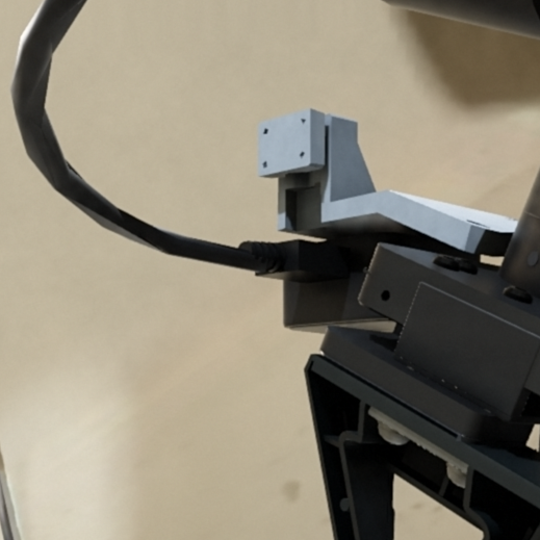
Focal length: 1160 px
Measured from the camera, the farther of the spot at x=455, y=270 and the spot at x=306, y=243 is the spot at x=306, y=243.
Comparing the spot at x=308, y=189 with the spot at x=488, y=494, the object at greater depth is the spot at x=308, y=189.
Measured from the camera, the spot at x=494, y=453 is 22 centimetres away.
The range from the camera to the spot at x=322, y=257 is 30 centimetres.
